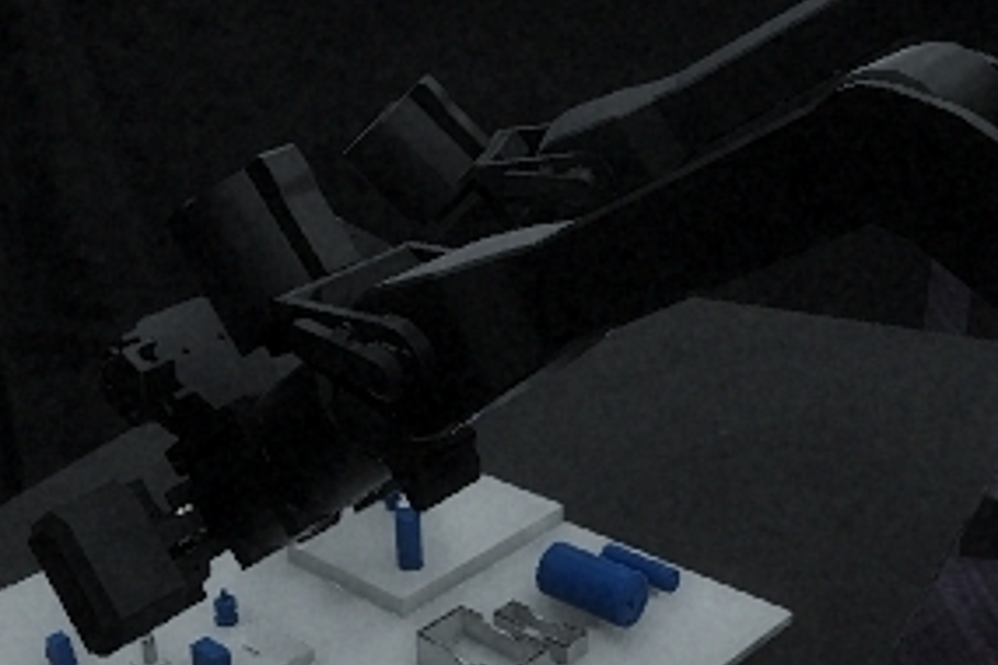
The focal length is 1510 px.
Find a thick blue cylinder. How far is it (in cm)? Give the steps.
Location: (565, 565)
Edges: (539, 563), (643, 605)
Size in pixels = sqrt((643 - 539)**2 + (605 - 563)**2) = 112 px
Actual size ~ 6.4 cm
Depth = focal length * actual size / size in pixels = 1510 * 6.4 / 112 = 86.3 cm
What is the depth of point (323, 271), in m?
0.564
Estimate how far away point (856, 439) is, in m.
1.088
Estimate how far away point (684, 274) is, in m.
0.438
